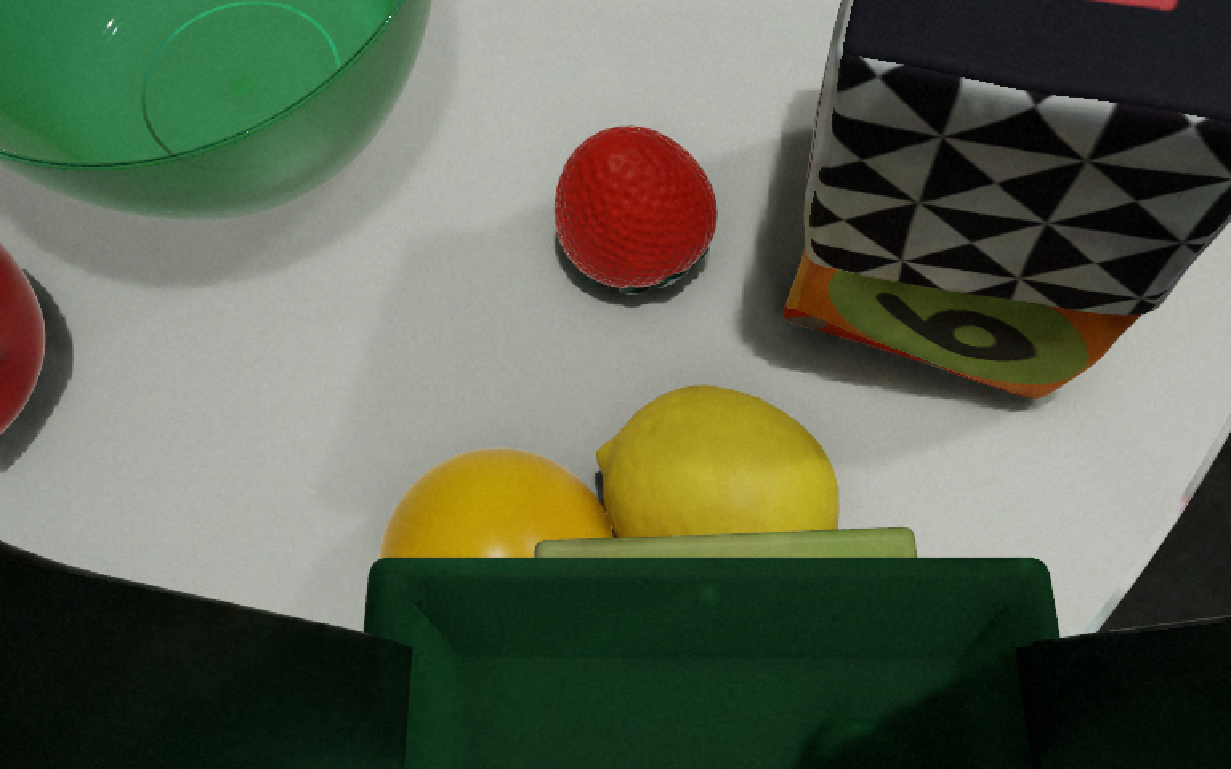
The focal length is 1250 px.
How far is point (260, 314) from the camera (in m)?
0.368
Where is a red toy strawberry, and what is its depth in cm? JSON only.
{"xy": [661, 213], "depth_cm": 33.2}
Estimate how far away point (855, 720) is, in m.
0.096
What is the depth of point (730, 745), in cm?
9.5
